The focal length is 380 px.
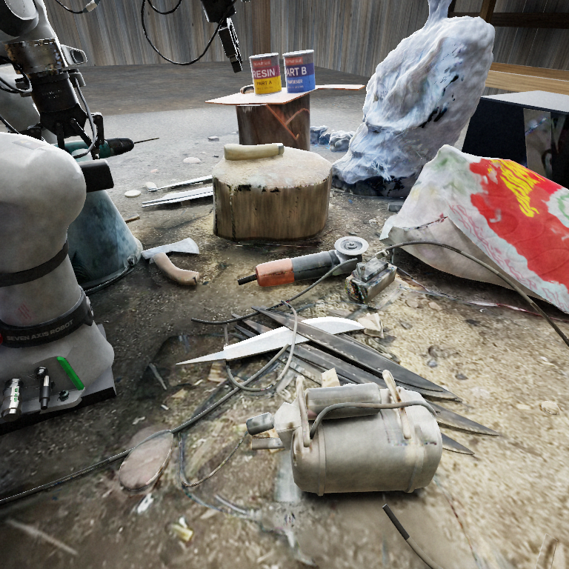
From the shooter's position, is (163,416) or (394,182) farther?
(394,182)

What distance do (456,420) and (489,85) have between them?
2328 mm

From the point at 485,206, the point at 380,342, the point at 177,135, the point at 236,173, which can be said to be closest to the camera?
the point at 380,342

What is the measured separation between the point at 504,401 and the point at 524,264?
0.32 m

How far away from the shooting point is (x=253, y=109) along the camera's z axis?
1.21 meters

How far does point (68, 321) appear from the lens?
21.97 inches

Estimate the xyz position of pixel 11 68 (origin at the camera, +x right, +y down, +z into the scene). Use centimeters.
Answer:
(-68.9, -54.5, 95.8)

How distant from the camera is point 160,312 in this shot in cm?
79.5

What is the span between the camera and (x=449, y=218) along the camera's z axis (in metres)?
0.79

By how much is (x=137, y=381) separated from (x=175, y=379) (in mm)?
65

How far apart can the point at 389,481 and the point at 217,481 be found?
22.7 centimetres

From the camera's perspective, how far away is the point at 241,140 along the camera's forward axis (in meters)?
1.33

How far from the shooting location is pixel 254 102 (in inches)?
47.60

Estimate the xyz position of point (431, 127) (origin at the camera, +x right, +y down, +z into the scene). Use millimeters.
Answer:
(429, -457, 1106)

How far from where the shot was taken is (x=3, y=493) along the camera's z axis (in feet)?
1.64

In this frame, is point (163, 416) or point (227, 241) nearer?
point (163, 416)

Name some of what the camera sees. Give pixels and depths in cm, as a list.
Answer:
- grey machete blade (234, 351): 67.8 cm
- small electrical box (367, 282): 82.1 cm
- wooden chopping stump (270, 193): 94.9 cm
- blue can (302, 78): 120.8 cm
- grey electric motor (370, 445): 44.0 cm
- pale wooden knife handle (241, 152): 100.4 cm

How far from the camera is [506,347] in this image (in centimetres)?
73.2
